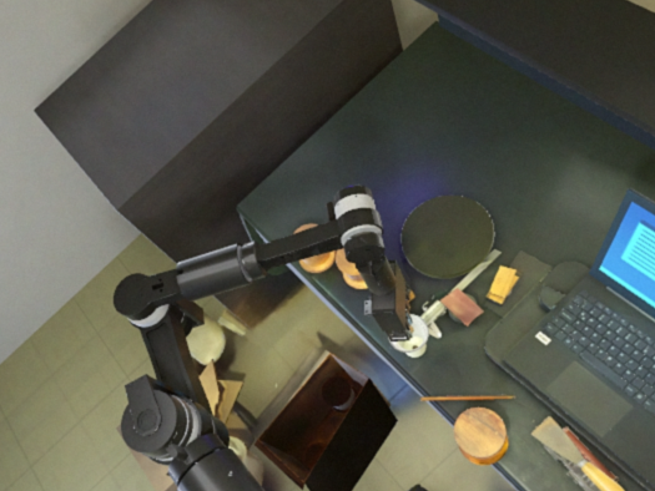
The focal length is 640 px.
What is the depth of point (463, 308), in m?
1.305
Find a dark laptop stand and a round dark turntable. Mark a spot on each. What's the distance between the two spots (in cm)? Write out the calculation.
Dark laptop stand: at (567, 271), depth ≈ 126.4 cm
Round dark turntable: at (431, 249), depth ≈ 138.1 cm
Offset in the image plane ≈ 24.4 cm
Depth offset = 138.1 - 126.4 = 11.7 cm
Distance = √(offset in the image plane² + depth offset²) = √(24.4² + 11.7²) = 27.1 cm
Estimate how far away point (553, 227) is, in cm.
132.6
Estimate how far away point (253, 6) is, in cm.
166.7
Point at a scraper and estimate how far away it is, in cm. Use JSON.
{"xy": [555, 443], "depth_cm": 114.8}
